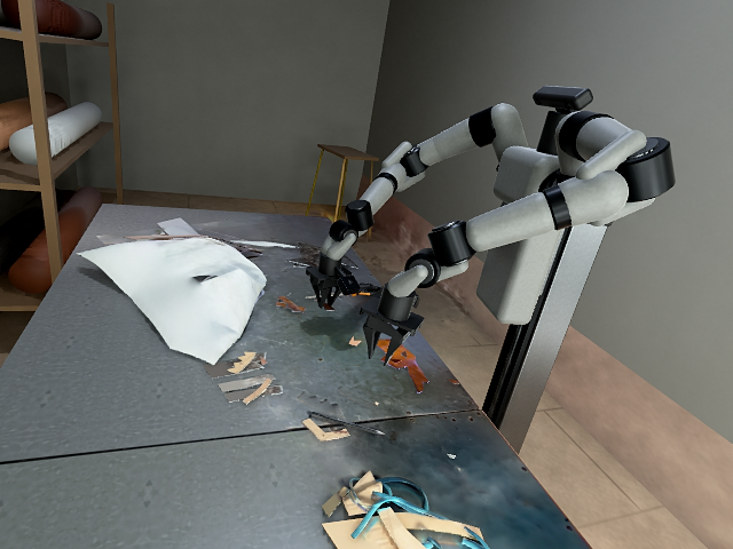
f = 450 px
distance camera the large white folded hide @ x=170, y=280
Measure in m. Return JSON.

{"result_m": 1.12}

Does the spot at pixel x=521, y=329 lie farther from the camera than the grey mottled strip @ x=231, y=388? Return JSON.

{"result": true}

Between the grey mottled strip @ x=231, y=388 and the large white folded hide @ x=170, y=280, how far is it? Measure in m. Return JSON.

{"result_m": 0.39}

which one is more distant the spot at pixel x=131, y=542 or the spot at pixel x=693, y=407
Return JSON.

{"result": "spot at pixel x=693, y=407"}

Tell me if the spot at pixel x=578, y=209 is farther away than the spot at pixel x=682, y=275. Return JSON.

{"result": false}

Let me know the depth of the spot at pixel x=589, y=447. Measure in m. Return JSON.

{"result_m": 2.17}

